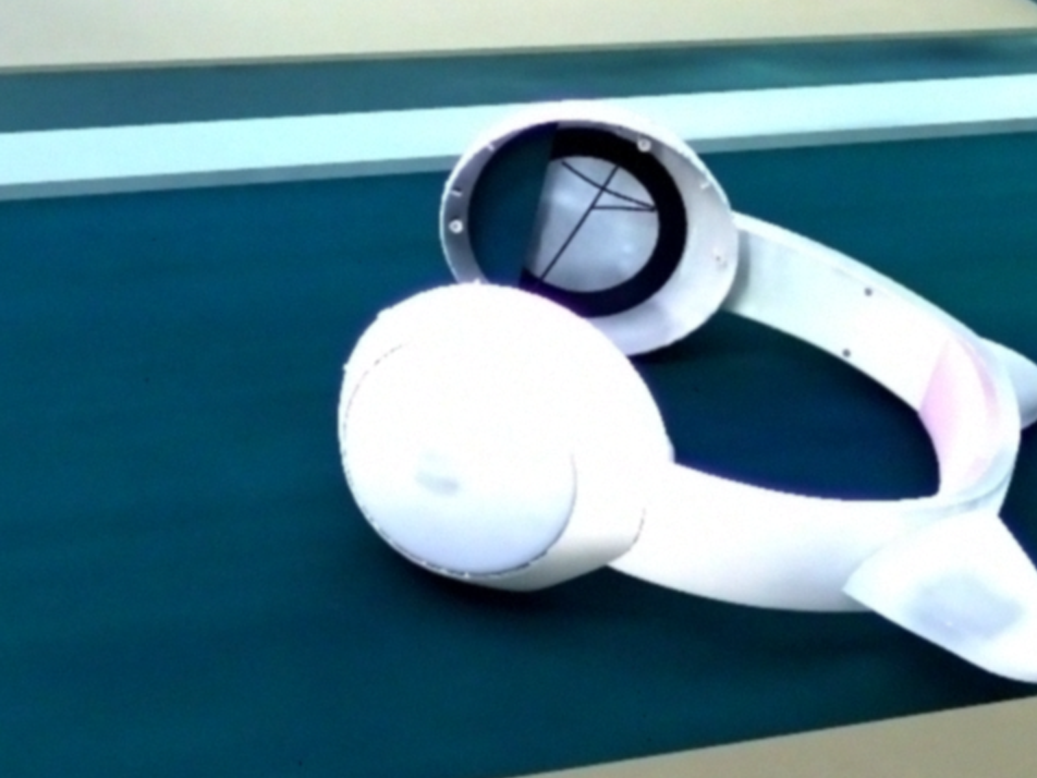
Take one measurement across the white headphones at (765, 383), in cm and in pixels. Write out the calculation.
Real size: about 17.5 cm
Edge pixels: (377, 315), (1020, 428)
Size in pixels = sqrt((1020 - 377)^2 + (428 - 315)^2) = 653 px
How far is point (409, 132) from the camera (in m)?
0.714
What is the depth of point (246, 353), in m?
0.587
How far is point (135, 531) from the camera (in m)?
0.509
